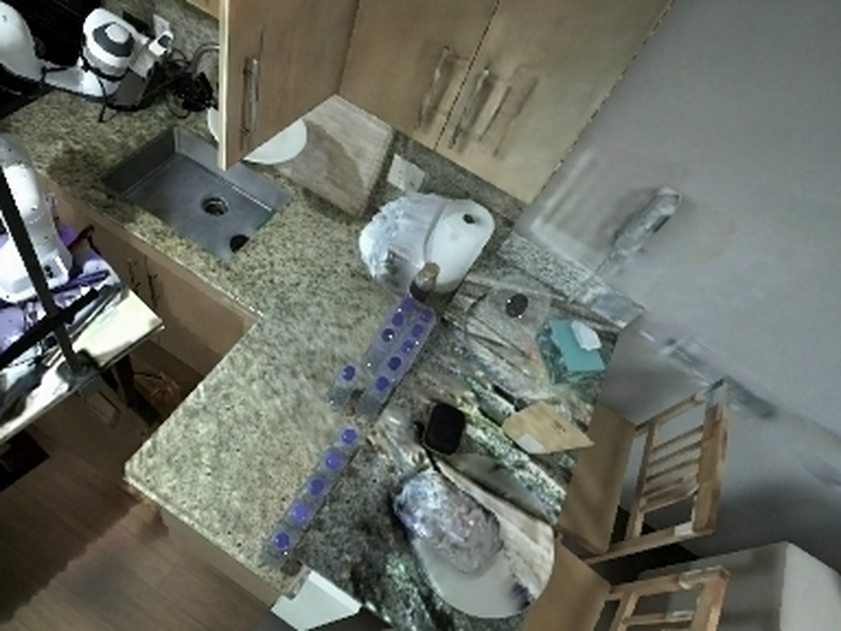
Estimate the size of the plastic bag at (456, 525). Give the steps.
Physical size: about 25.9 cm
Edges: (404, 482), (492, 555)
Apparent size = sqrt((492 - 404)^2 + (555 - 482)^2) = 114 px
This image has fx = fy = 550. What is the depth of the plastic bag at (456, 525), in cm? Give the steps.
Distance from the camera = focal length * physical size / apparent size = 550 * 25.9 / 114 = 125.0 cm
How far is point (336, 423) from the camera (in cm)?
152.9
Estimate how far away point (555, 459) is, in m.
1.485
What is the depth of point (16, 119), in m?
1.856
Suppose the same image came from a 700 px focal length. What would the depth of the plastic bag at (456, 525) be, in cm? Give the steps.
Distance from the camera = focal length * physical size / apparent size = 700 * 25.9 / 114 = 159.0 cm
